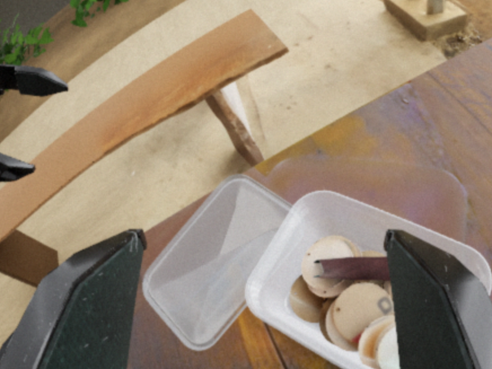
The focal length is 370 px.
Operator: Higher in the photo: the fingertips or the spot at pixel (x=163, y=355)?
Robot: the fingertips
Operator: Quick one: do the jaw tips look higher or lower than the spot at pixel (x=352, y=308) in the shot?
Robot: higher
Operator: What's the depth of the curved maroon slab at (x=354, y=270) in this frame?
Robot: roughly 11.4 in
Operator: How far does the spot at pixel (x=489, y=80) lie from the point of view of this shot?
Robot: roughly 14.4 in
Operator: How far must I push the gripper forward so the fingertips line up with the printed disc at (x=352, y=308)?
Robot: roughly 4.4 in
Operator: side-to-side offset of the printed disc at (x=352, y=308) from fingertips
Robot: right by 2.4 in
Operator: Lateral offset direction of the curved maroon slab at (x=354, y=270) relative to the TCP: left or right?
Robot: right
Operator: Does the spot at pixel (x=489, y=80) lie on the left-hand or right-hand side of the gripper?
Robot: right
